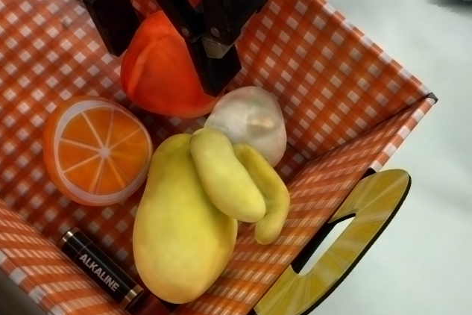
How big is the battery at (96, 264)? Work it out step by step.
Real size ≈ 5.0 cm
Opposite edges: (64, 234), (136, 302)
Size in pixels = sqrt((136 - 64)^2 + (302 - 234)^2) = 99 px
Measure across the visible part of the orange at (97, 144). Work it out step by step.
Real size ≈ 5.3 cm
Opposite edges: (82, 204), (109, 100)
Size in pixels = sqrt((109 - 82)^2 + (204 - 100)^2) = 107 px
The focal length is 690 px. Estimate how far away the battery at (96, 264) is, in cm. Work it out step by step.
Depth = focal length * real size / size in pixels = 690 * 5.0 / 99 = 34.8 cm
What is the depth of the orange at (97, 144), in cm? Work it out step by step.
Depth = focal length * real size / size in pixels = 690 * 5.3 / 107 = 34.2 cm
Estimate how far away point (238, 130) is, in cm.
33.0
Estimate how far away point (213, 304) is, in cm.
30.7
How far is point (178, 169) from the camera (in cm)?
30.6
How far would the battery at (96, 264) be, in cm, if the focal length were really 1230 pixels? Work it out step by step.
Depth = focal length * real size / size in pixels = 1230 * 5.0 / 99 = 62.1 cm
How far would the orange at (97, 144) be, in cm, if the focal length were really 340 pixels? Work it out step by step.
Depth = focal length * real size / size in pixels = 340 * 5.3 / 107 = 16.8 cm
